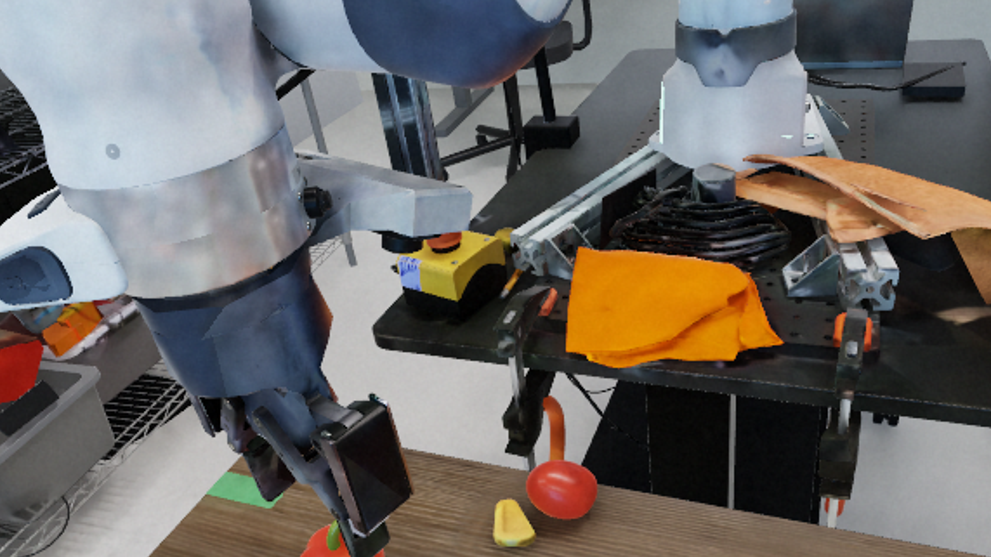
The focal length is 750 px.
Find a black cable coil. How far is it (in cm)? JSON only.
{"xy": [644, 216], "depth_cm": 70.9}
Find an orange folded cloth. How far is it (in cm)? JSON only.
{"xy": [625, 311], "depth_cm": 65.1}
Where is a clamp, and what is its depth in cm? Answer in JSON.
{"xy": [525, 422], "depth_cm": 67.0}
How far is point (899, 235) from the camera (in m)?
0.665
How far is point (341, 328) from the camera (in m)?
2.083
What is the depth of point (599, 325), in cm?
64.4
